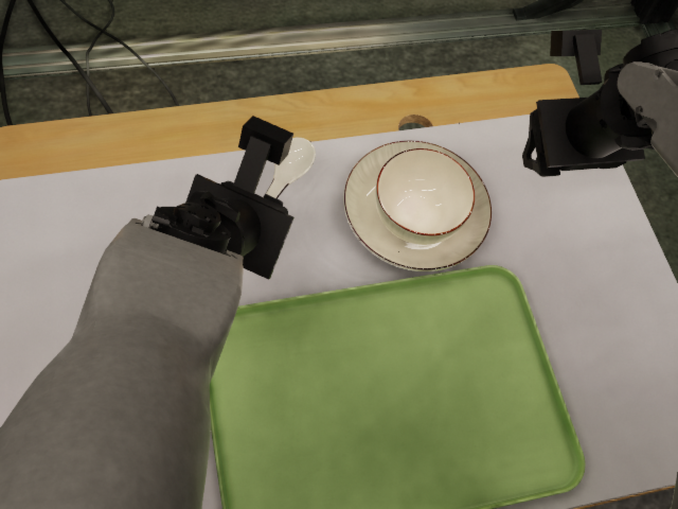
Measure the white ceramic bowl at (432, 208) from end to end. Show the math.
True size ≈ 11.8 cm
Edges: (375, 196), (474, 196)
Apparent size = 474 - 375 = 99 px
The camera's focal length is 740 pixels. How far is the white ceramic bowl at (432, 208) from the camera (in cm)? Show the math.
Distance from the camera = focal length * true size / apparent size = 740 * 11.8 / 99 = 88.2 cm
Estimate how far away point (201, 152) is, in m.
0.956
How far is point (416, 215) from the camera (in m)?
0.890
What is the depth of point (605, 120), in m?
0.640
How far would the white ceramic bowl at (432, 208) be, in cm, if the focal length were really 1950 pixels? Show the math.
Distance from the camera = focal length * true size / apparent size = 1950 * 11.8 / 99 = 232.4 cm
